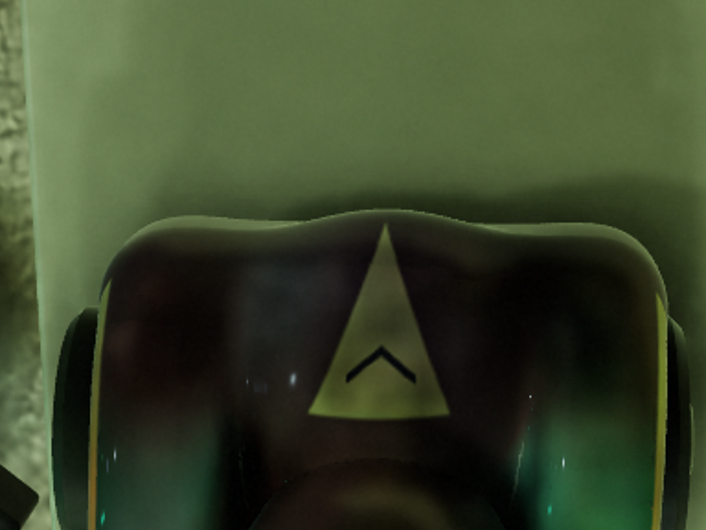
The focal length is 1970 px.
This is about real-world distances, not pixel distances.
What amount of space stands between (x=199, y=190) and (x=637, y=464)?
0.058m

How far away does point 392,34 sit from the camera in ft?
0.659

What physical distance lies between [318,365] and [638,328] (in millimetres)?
29

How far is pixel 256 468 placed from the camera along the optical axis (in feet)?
0.594

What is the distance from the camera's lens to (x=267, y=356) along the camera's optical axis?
178mm

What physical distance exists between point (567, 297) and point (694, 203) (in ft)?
0.099

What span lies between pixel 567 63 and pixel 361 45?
21 mm

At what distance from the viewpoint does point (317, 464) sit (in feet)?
0.580

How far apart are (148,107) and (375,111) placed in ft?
0.077

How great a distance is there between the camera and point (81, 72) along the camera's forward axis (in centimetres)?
20.4

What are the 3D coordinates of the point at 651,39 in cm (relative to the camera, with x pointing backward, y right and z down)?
(-19.9, 3.0, -2.3)

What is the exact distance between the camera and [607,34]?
199 mm

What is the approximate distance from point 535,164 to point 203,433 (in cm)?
4.9

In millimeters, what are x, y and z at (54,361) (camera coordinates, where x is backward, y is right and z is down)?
(-212, -32, 10)

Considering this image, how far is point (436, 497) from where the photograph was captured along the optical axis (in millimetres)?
173

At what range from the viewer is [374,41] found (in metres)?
0.201

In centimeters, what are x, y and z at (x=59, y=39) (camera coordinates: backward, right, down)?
(-20.3, -3.0, -2.3)

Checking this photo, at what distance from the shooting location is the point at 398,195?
0.672ft
